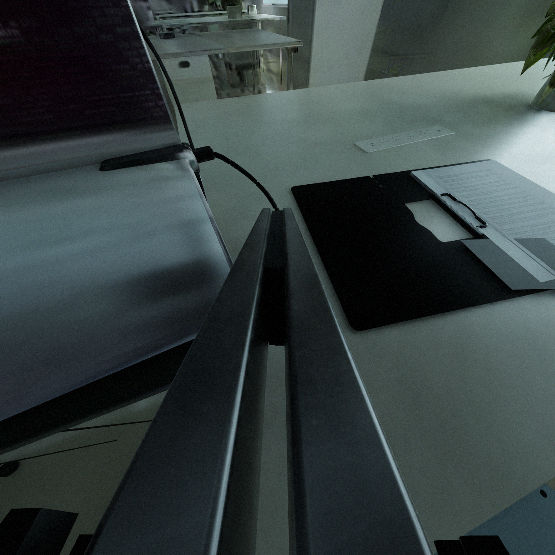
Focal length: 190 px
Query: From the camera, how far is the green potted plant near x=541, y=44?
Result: 593 millimeters.
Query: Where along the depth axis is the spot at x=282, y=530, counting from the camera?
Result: 149 millimeters.
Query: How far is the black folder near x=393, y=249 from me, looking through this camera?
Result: 303 millimeters.
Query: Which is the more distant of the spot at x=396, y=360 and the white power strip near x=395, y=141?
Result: The white power strip near x=395, y=141.
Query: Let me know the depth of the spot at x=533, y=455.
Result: 170 millimeters.
